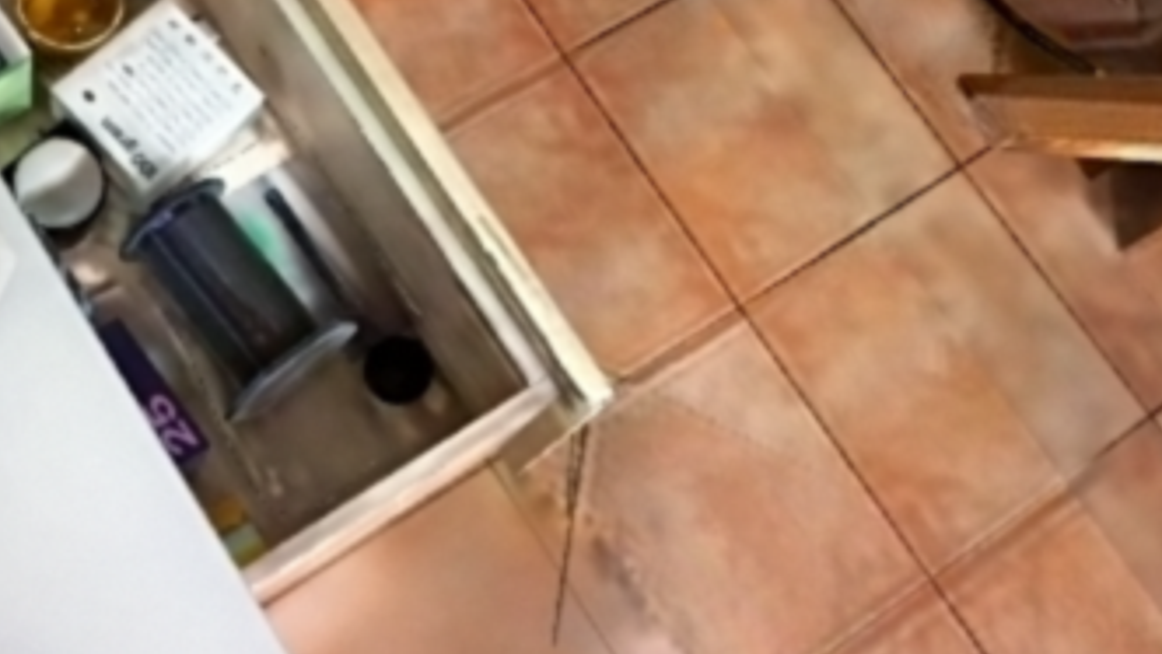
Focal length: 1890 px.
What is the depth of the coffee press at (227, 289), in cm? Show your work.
Physical size ≈ 14.8 cm
Opposite edges: (163, 203), (299, 384)
Apparent size = √((299 - 163)² + (384 - 203)²) = 226 px
Distance from the camera = focal length × physical size / apparent size = 1890 × 14.8 / 226 = 123.8 cm
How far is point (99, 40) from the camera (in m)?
1.26
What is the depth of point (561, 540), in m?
1.97
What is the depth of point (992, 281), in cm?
218.8
